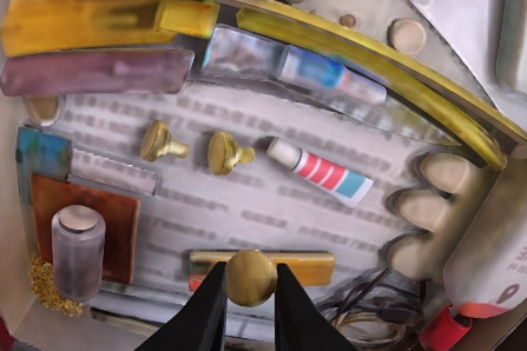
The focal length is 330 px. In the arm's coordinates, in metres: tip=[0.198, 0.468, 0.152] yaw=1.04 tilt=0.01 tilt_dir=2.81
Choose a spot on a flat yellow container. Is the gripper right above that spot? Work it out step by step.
Flat yellow container: at (61, 22)
Where the gripper would land: (253, 192)
Offset right in the picture ≈ -0.073 m
Offset up in the picture ≈ 0.083 m
Picture right, in the arm's axes = (cos(yaw), sin(yaw)) = (cos(1.04), sin(1.04)) = (0.506, 0.862)
Picture up, in the arm's axes = (-sin(yaw), cos(yaw)) = (-0.862, 0.506)
Move = offset right · picture right + offset up · picture up = -0.073 · (0.506, 0.862) + 0.083 · (-0.862, 0.506) = (-0.108, -0.021) m
New position = tip + move = (0.198, 0.468) + (-0.108, -0.021) = (0.090, 0.447) m
Distance to move = √((-0.108)² + (-0.021)²) = 0.110 m
Lined up (within 0.02 m)? 0.110 ≥ 0.02, so no
